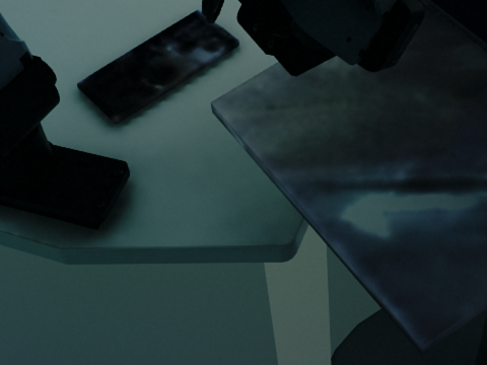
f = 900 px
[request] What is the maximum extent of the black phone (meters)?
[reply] Maybe 0.168m.
